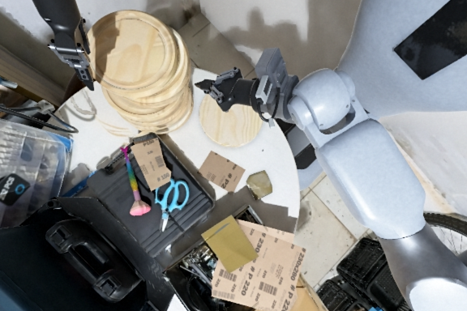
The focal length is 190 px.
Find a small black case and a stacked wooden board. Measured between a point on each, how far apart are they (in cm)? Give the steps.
Small black case: pixel (96, 254), depth ≈ 42.7 cm
Stacked wooden board: pixel (134, 41), depth ≈ 43.1 cm
Difference in the image plane ≈ 49.2 cm
Depth difference = 43.1 − 42.7 = 0.4 cm
Straight-line distance = √(difference in the image plane² + depth difference²) = √(49.2² + 0.4²) = 49.2 cm
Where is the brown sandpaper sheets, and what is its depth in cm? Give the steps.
Location: (279, 259)
Edge pixels: (249, 306), (269, 235)
Size in the image = √((269 − 249)² + (306 − 235)²) = 74 px
Real size ≈ 18.7 cm
Depth = focal length × real size / size in the image = 190 × 18.7 / 74 = 48.0 cm
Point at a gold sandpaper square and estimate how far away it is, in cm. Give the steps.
Location: (235, 251)
Edge pixels: (216, 224), (243, 265)
Size in the image = √((243 − 216)² + (265 − 224)²) = 49 px
Real size ≈ 12.9 cm
Depth = focal length × real size / size in the image = 190 × 12.9 / 49 = 50.0 cm
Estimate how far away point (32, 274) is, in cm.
33.9
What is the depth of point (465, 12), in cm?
19.2
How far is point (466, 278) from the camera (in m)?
0.248
